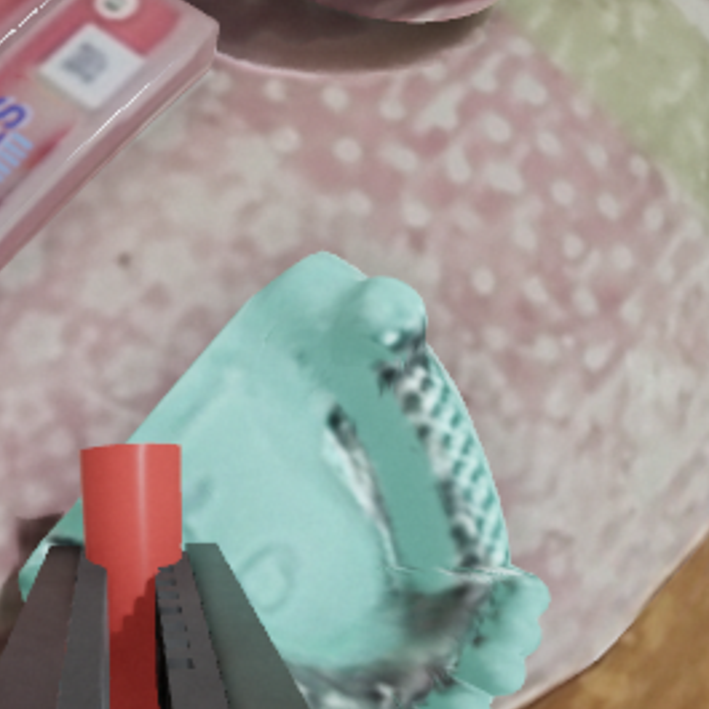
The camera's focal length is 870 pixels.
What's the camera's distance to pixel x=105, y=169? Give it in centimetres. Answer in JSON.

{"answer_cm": 13.2}

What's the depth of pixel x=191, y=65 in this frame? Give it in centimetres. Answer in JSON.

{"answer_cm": 13.0}

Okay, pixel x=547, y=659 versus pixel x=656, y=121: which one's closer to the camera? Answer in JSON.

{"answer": "pixel x=547, y=659"}

